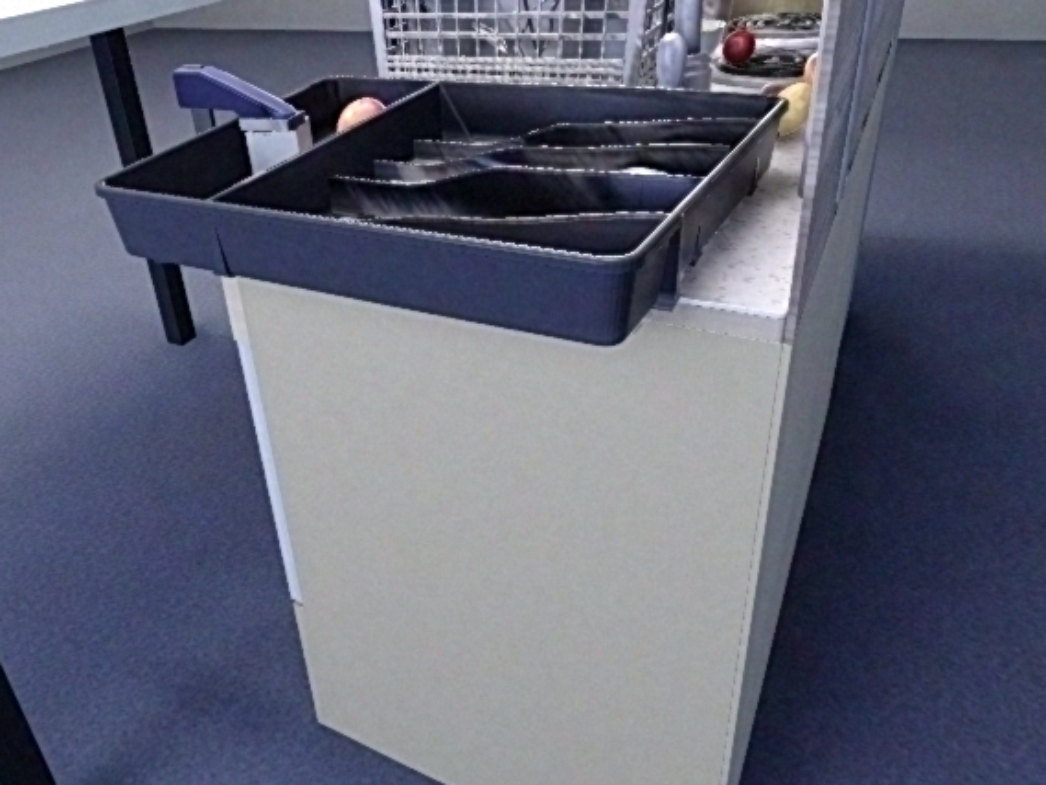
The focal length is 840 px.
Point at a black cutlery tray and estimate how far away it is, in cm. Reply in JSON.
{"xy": [528, 219], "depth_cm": 46.2}
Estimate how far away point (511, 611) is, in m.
0.64
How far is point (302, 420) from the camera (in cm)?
66.1
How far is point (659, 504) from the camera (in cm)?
52.3
